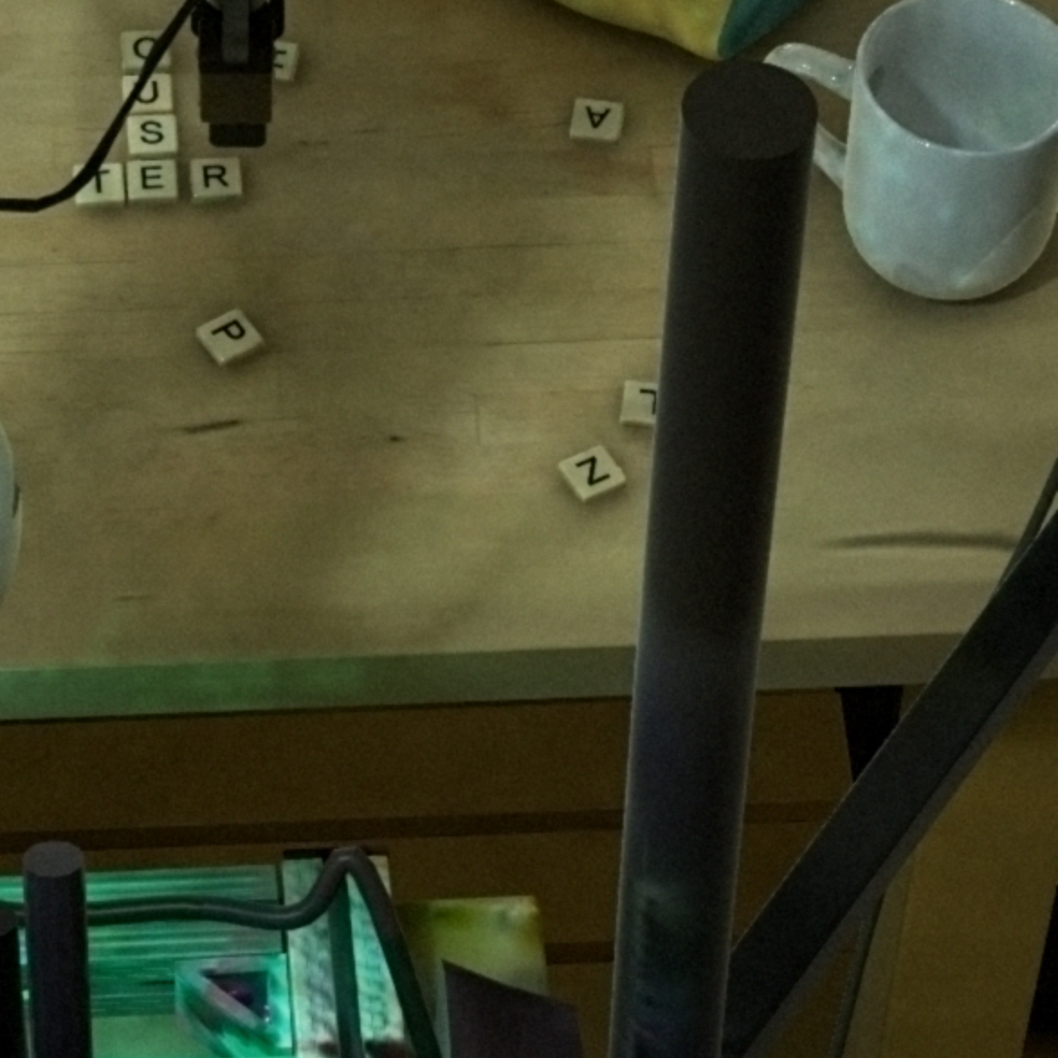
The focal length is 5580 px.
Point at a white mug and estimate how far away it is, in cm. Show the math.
Location: (939, 74)
Edges: (895, 3), (1001, 288)
Apparent size = sqrt((1001 - 895)^2 + (288 - 3)^2) = 304 px
Real size ≈ 11.3 cm
Depth = focal length * real size / apparent size = 5580 * 11.3 / 304 = 207.4 cm
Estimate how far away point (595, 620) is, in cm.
199.9
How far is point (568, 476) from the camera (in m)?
2.034
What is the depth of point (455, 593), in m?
2.007
